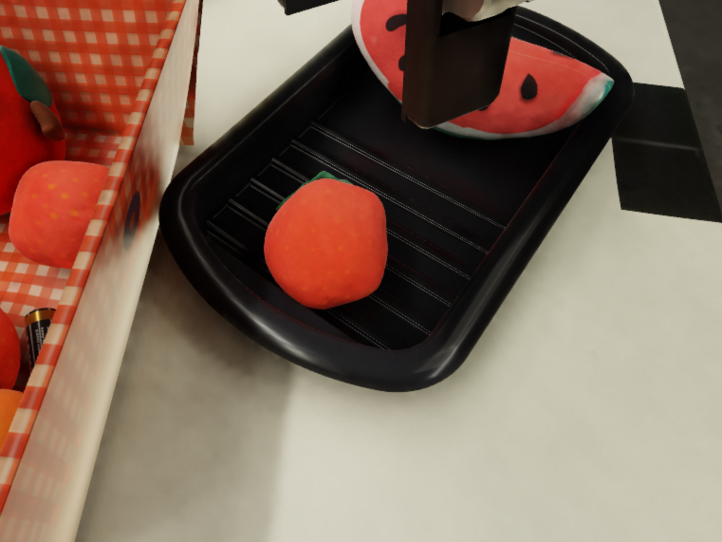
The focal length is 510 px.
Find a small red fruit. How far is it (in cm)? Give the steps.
Location: (333, 229)
Opposite edges: (301, 304), (355, 186)
Span in pixels = sqrt((355 - 301)^2 + (304 - 186)^2) = 130 px
True span: about 5.4 cm
Distance = focal length * true span / span in pixels = 510 * 5.4 / 130 = 21.2 cm
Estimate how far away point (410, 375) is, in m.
0.190
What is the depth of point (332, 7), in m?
0.358
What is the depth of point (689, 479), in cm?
19.8
